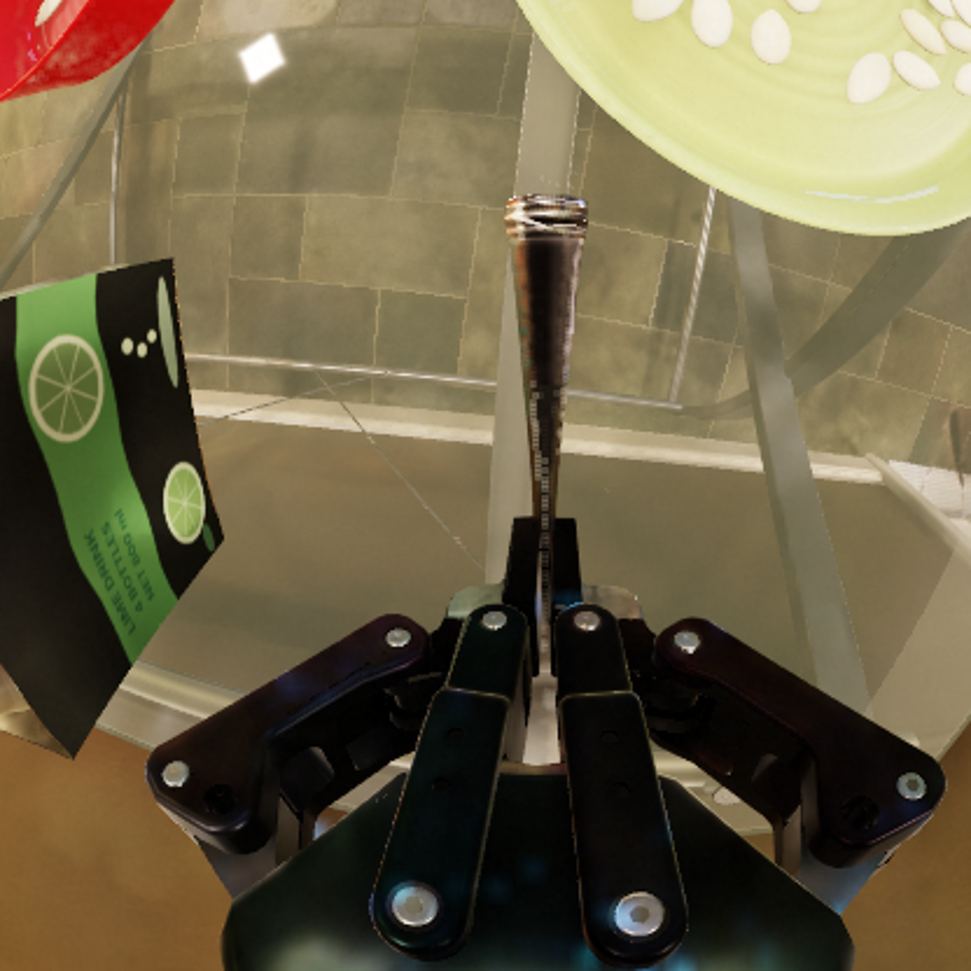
[request] Determine which is closer to the fingertips between the green plate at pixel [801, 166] and the red bowl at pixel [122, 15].
[reply] green plate
